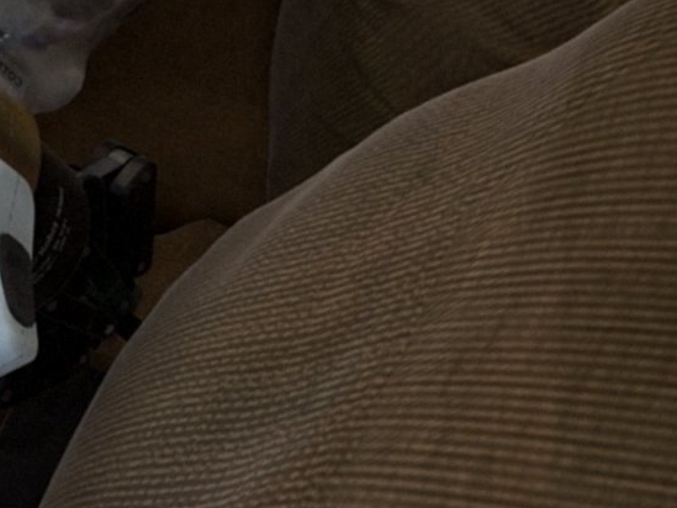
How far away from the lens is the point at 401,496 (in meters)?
0.327

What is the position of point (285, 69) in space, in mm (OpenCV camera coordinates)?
(-27, -94, 722)

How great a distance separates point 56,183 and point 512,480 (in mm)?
262

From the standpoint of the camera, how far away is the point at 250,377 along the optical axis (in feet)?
1.409

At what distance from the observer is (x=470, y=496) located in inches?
12.49

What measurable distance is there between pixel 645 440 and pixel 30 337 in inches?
8.97

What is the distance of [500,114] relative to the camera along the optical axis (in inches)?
17.32

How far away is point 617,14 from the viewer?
42.3 centimetres

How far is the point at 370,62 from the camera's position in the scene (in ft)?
2.082

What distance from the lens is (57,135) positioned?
747mm

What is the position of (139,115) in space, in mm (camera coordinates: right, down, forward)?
(-108, -75, 759)

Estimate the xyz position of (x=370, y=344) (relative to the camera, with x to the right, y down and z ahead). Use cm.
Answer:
(0.9, 2.5, 38.7)

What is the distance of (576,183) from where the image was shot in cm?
37.1

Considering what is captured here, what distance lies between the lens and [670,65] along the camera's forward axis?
1.221 ft

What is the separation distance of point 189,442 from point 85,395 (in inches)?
10.10

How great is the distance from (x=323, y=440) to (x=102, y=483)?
5.17 inches

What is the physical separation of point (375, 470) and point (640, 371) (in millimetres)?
66
